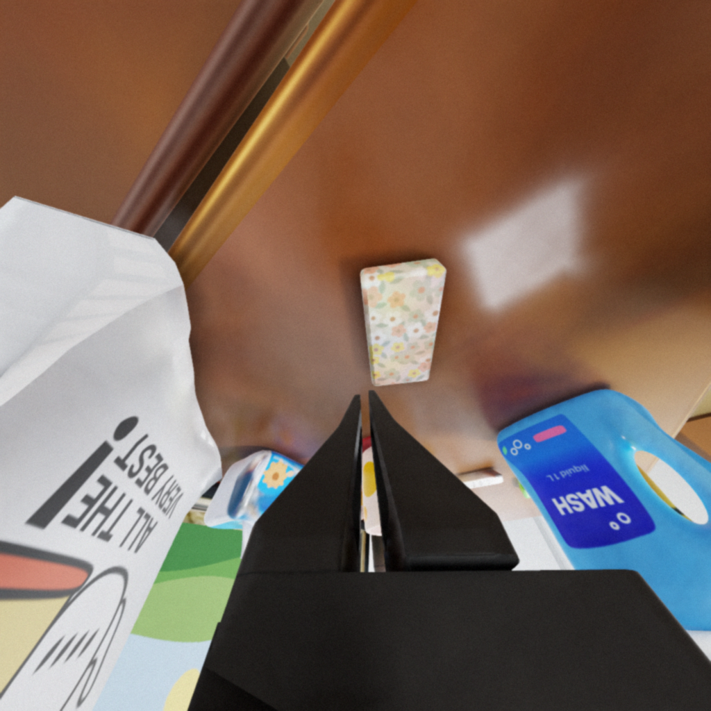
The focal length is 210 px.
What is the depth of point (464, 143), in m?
0.11
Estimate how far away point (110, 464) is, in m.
0.13
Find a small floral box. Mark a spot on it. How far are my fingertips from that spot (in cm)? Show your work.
Where the fingertips would meet: at (365, 402), depth ≈ 11.6 cm
Small floral box: at (389, 314), depth ≈ 14.8 cm
Forward = object depth − fingertip depth = 14.8 − 11.6 = 3.2 cm
Right of the fingertips ≈ 1.9 cm
Down from the fingertips ≈ -5.4 cm
Total distance = √(forward² + right² + down²) = √(3.2² + 1.9² + (-5.4)²) = 6.6 cm
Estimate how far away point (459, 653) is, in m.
0.03
